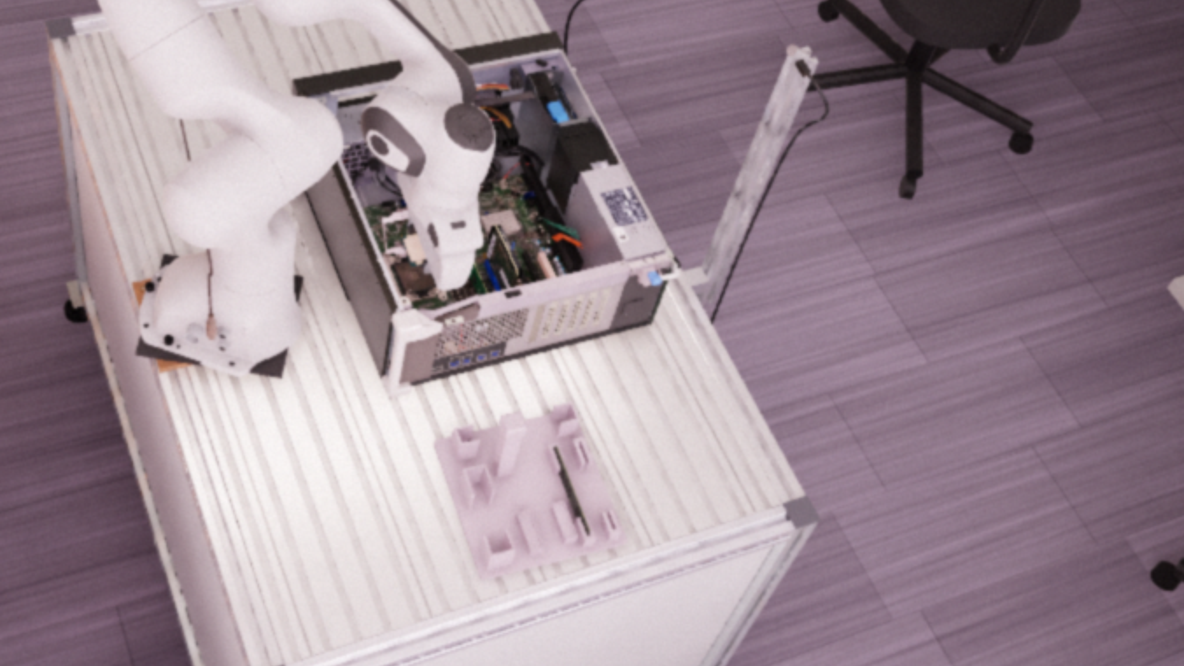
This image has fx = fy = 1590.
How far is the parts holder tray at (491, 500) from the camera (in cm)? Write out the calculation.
Physical size ≈ 21.5 cm
Edge pixels: (503, 415), (554, 562)
Size in pixels = sqrt((554 - 503)^2 + (562 - 415)^2) = 156 px
Distance = focal length * physical size / size in pixels = 1590 * 21.5 / 156 = 219.1 cm
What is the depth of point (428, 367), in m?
2.21
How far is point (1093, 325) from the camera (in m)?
3.58
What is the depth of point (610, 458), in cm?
222.1
